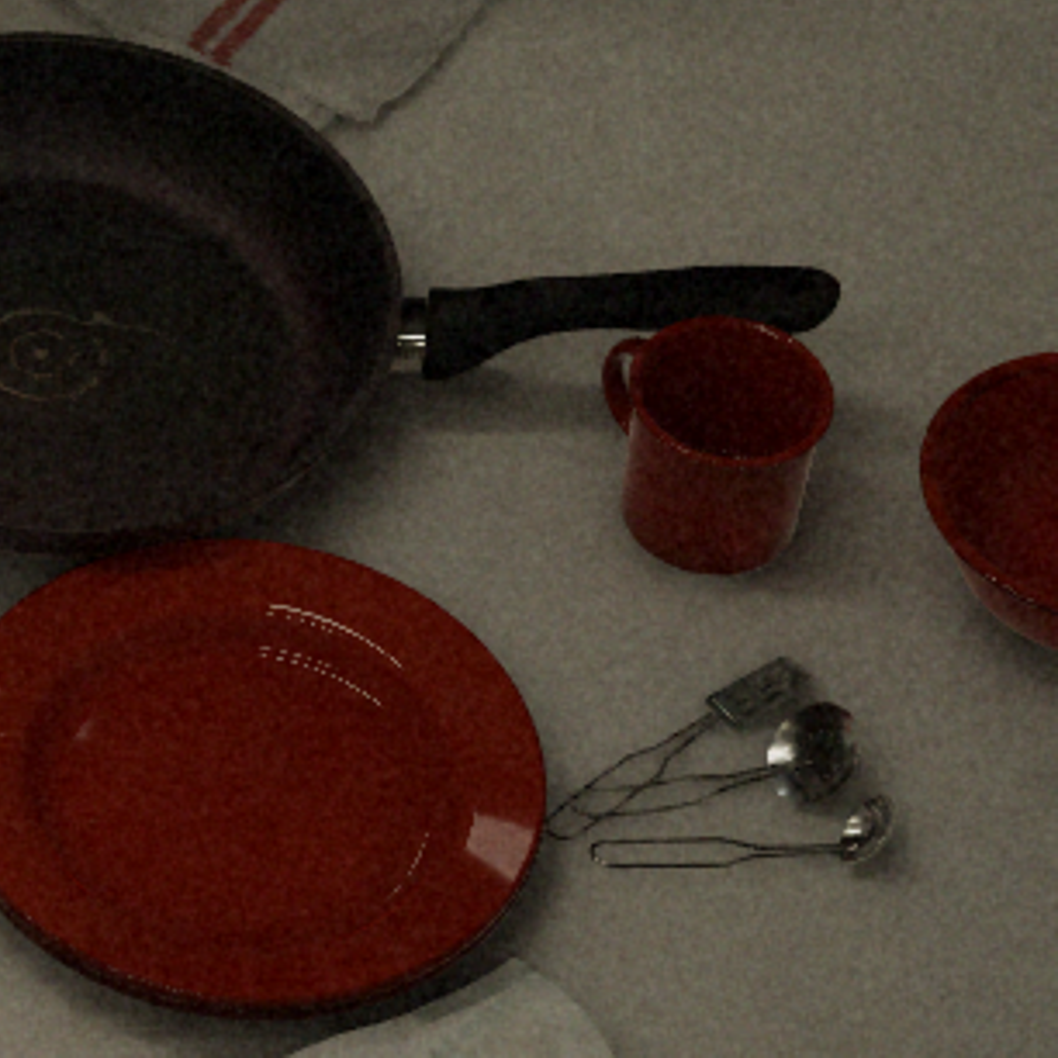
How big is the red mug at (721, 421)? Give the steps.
Actual span ≈ 11.6 cm
Edge pixels: (706, 314), (744, 573)
Apparent span = √((744 − 706)² + (573 − 314)²) = 262 px
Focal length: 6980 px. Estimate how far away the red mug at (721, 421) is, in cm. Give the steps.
Distance from the camera = focal length × actual span ÷ apparent span = 6980 × 11.6 ÷ 262 = 309.0 cm
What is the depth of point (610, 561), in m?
3.105
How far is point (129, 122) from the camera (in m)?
3.247
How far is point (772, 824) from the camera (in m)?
3.003
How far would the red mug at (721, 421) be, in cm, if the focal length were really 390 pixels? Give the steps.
Distance from the camera = focal length × actual span ÷ apparent span = 390 × 11.6 ÷ 262 = 17.3 cm
